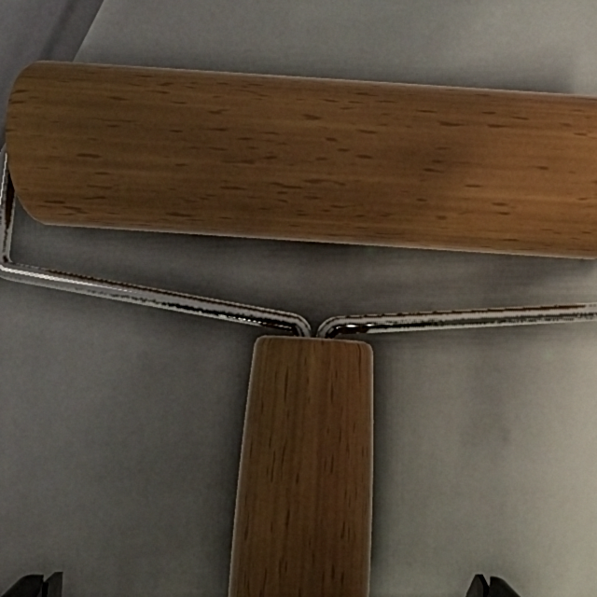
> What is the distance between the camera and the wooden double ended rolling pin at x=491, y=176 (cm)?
9.4 cm
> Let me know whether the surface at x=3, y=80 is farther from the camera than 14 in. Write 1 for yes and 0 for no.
0
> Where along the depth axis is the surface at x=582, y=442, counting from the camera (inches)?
4.6 in
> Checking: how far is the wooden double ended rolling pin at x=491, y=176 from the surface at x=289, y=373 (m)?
0.045 m
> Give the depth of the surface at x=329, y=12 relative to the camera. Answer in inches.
4.9 in
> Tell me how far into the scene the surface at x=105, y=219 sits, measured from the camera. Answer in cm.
10.2 cm
